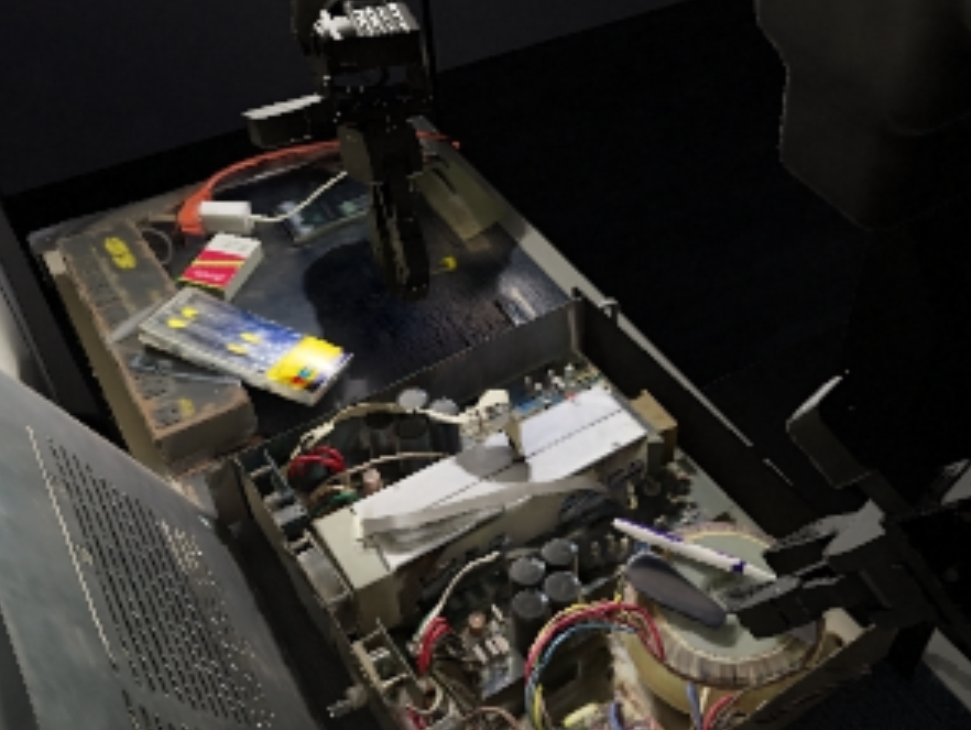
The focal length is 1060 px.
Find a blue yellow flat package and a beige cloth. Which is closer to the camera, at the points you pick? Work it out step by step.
Blue yellow flat package: at (288, 358), depth ≈ 110.2 cm
Beige cloth: at (470, 203), depth ≈ 135.0 cm
Comparison: 110.2 < 135.0
Closer to the camera: blue yellow flat package
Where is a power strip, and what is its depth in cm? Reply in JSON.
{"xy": [206, 407], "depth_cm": 104.8}
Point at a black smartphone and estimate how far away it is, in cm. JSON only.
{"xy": [348, 206], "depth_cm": 133.7}
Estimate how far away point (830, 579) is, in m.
0.65
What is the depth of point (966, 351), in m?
1.38
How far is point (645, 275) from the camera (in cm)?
245.6
